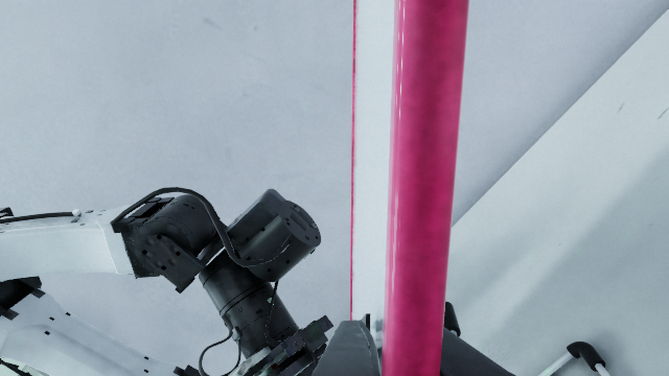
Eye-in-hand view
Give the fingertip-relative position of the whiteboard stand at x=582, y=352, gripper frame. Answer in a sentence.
Relative to the jaws and in their own frame, the whiteboard stand at x=582, y=352 is 15.8 cm right, 13.1 cm down and 16.9 cm forward.
